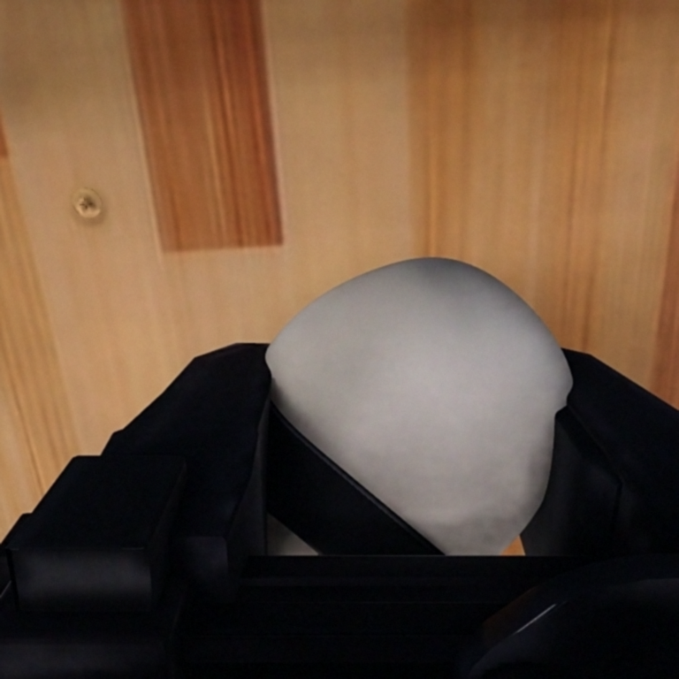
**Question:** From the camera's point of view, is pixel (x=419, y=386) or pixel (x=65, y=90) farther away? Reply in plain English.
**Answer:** Between pixel (x=65, y=90) and pixel (x=419, y=386), the object deeper in the scene is pixel (x=65, y=90).

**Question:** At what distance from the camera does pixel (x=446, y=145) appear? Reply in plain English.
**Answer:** From the viewpoint of this photo, pixel (x=446, y=145) is 15.2 cm away.

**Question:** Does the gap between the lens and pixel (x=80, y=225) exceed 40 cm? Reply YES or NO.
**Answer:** NO

